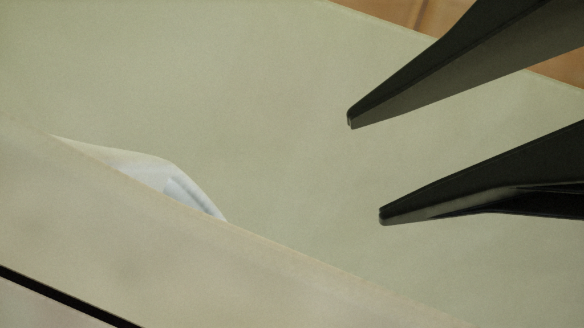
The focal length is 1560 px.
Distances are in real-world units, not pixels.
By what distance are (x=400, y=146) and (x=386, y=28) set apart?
0.046 meters

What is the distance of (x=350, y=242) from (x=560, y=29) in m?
0.192

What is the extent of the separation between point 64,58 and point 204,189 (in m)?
0.072

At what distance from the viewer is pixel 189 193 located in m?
0.348

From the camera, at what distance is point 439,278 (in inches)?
21.93

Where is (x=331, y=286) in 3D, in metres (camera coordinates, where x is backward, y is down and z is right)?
(-0.247, 0.019, 0.006)

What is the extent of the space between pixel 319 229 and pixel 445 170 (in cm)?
5.1

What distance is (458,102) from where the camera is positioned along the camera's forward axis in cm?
57.4

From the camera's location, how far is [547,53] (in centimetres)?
40.1

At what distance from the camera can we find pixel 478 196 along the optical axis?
15.14 inches

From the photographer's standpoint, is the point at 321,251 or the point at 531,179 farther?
the point at 321,251

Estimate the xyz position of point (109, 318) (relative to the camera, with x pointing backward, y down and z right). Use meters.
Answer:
(-0.246, 0.024, -0.029)

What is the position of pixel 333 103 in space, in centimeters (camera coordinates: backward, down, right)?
(-57.2, -2.2, 1.5)

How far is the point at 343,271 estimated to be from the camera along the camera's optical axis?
0.826 feet

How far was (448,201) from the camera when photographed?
1.238 feet

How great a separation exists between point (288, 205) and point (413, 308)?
12.36 inches

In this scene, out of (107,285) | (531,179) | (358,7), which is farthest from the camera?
(358,7)

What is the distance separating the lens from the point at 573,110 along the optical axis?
0.575 m

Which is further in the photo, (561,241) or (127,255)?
(561,241)

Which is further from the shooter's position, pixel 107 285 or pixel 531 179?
pixel 531 179

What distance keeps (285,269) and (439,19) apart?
4.393ft

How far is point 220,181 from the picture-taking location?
0.563 metres

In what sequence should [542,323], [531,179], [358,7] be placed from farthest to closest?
[358,7] > [542,323] > [531,179]
